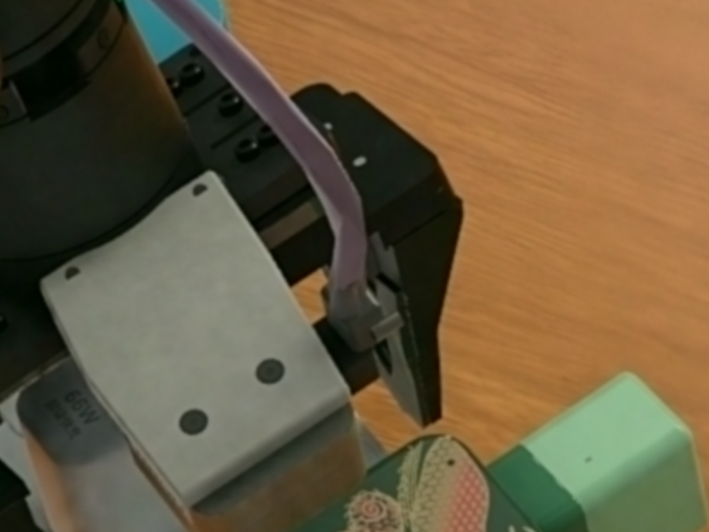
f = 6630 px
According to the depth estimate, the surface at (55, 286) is one hundred forty-six centimetres from the camera.
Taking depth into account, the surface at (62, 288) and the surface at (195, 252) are three centimetres apart.
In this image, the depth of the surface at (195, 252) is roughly one hundred forty-five centimetres.
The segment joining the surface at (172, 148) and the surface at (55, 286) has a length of four centimetres.
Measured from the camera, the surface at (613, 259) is one hundred sixty-two centimetres away.
